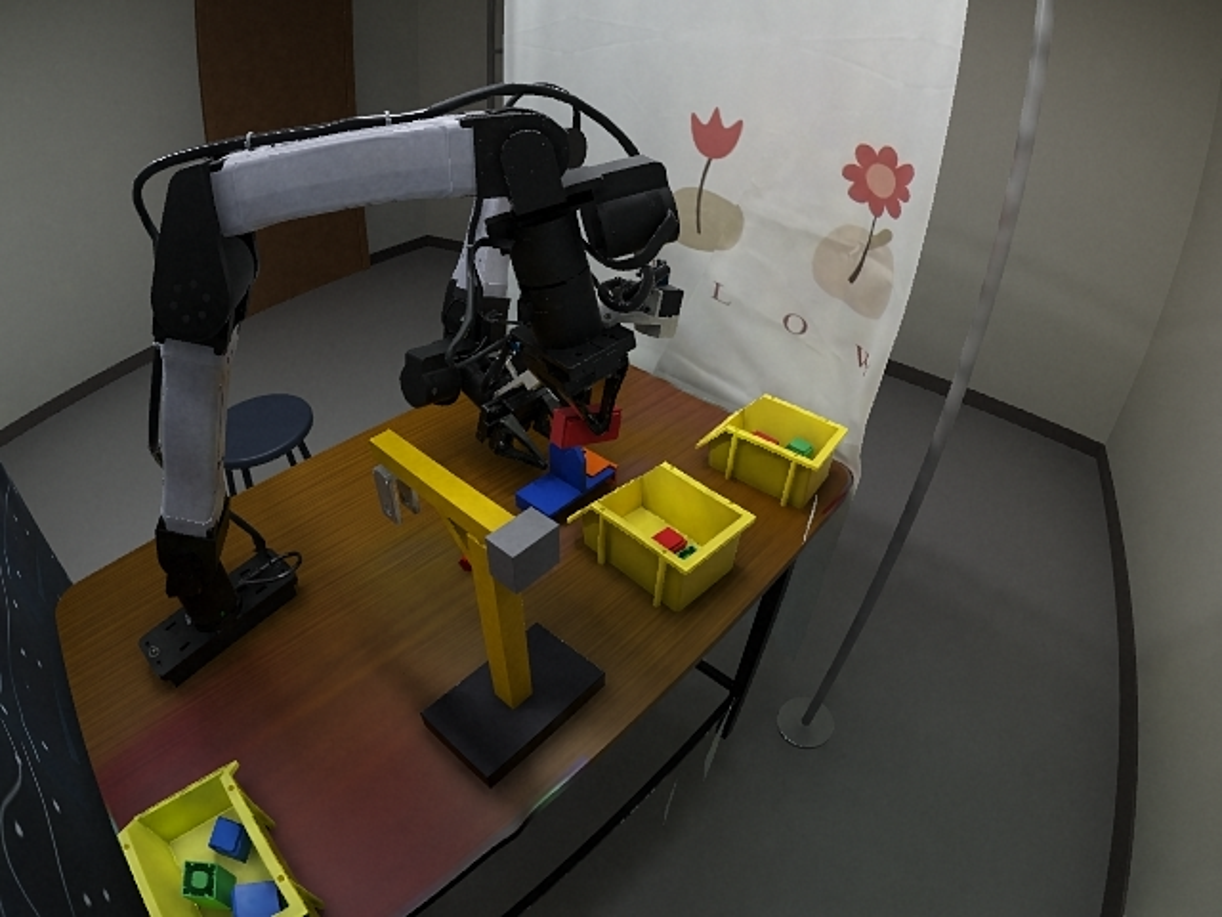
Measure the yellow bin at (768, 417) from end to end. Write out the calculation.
Physical size ≈ 16.5 cm
Edges: (722, 422), (828, 473)
Size in the image = √((828 - 722)² + (473 - 422)²) = 118 px
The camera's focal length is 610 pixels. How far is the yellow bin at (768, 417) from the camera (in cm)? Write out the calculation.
Distance from the camera = focal length × physical size / size in the image = 610 × 16.5 / 118 = 85.3 cm
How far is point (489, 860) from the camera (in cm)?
100.6
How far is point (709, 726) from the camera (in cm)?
108.9
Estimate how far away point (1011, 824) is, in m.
1.01
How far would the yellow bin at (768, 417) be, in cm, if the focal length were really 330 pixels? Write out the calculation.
Distance from the camera = focal length × physical size / size in the image = 330 × 16.5 / 118 = 46.1 cm
